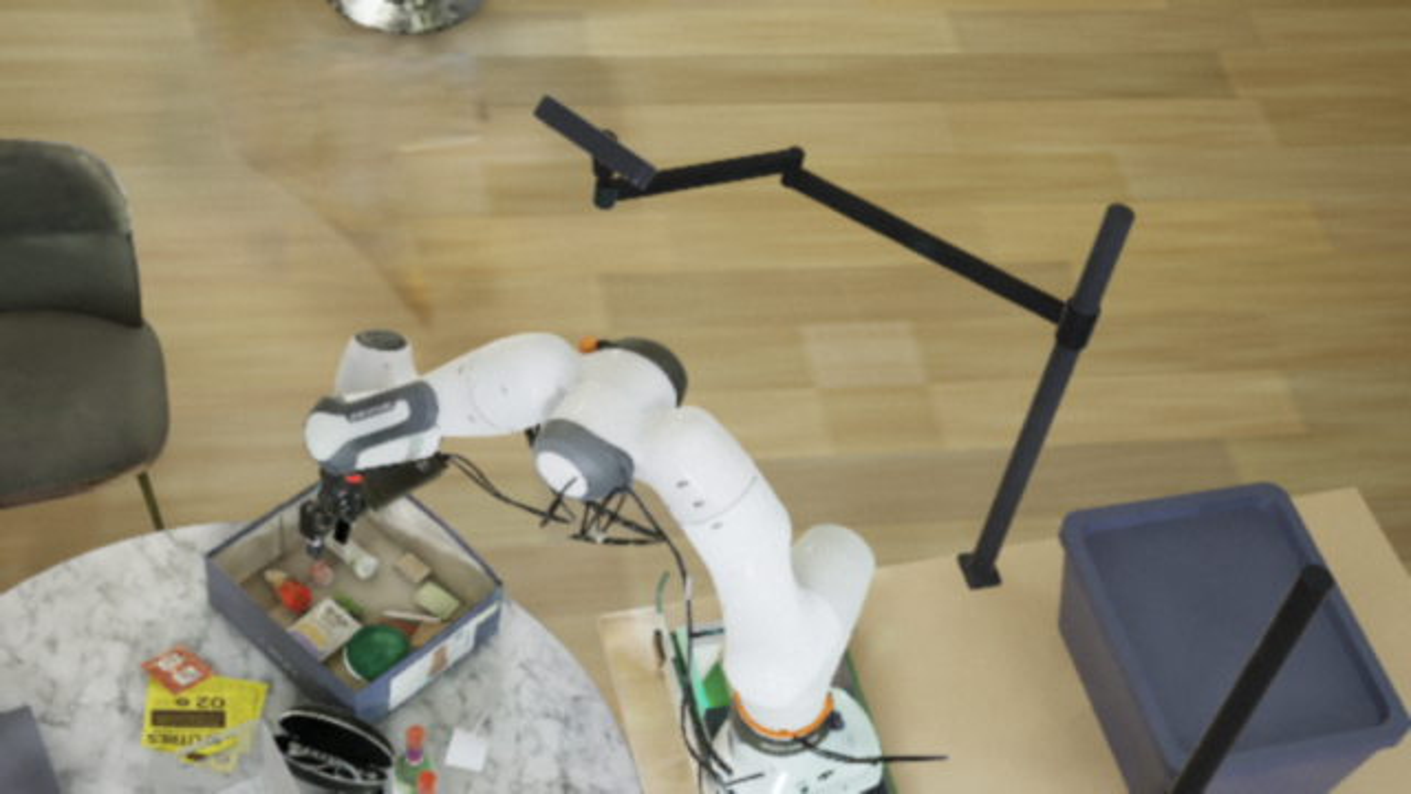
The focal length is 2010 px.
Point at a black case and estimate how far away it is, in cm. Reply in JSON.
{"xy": [300, 720], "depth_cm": 268.0}
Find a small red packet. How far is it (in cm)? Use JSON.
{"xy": [181, 660], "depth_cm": 273.3}
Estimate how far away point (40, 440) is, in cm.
328.8
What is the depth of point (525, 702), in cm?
277.3
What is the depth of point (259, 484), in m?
3.854
